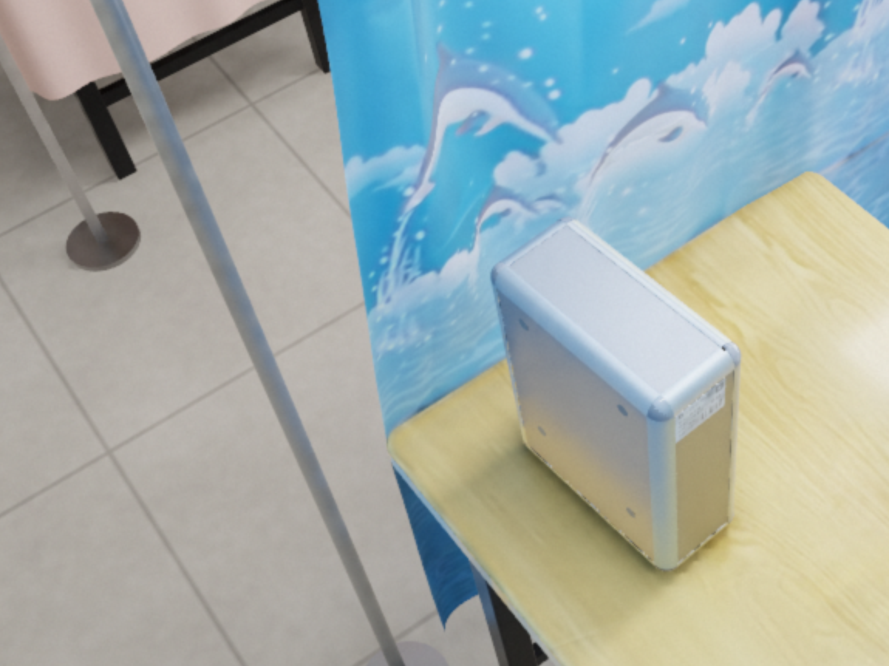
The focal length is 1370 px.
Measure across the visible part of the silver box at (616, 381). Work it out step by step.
Actual span ≈ 30.6 cm
Opposite edges: (493, 265), (734, 492)
Span in pixels = √((734 − 493)² + (492 − 265)²) = 331 px
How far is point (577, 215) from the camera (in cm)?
134.7
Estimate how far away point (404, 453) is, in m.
1.40
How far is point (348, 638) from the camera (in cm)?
209.5
